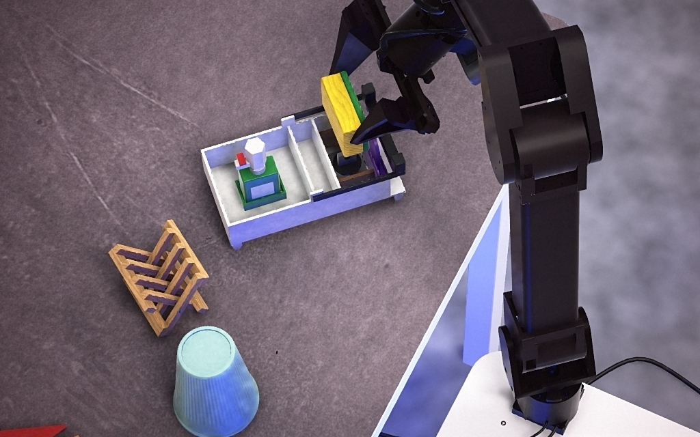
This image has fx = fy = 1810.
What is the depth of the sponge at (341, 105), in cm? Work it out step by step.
True size ≈ 8.4 cm
Opposite edges: (329, 75), (361, 152)
Apparent size = √((361 - 329)² + (152 - 75)²) = 83 px
Depth = focal length · true size / apparent size = 1810 · 8.4 / 83 = 183.2 cm
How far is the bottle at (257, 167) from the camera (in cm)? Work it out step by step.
True size ≈ 3.9 cm
Opposite edges: (238, 173), (275, 162)
Apparent size = √((275 - 238)² + (173 - 162)²) = 39 px
Depth = focal length · true size / apparent size = 1810 · 3.9 / 39 = 181.0 cm
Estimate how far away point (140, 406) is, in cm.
178.6
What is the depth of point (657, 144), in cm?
282.7
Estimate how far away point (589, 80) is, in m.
1.462
